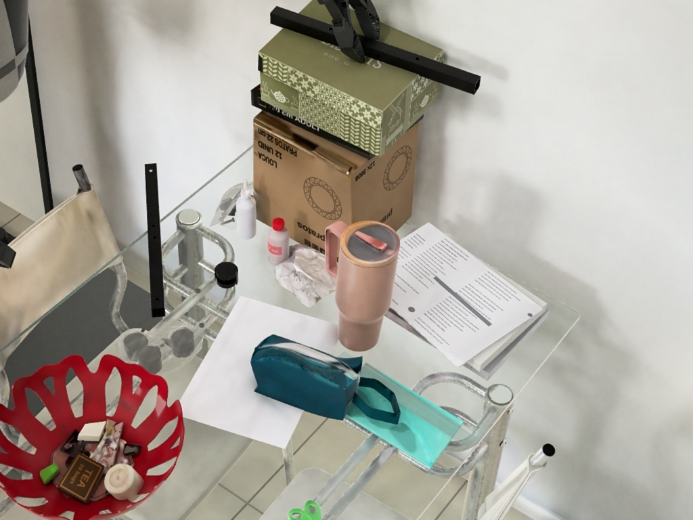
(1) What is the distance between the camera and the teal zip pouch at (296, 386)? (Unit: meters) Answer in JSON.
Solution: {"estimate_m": 2.10}
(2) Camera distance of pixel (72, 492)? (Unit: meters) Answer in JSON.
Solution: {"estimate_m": 1.95}
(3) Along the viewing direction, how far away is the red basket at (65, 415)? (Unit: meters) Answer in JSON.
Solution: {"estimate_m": 2.05}
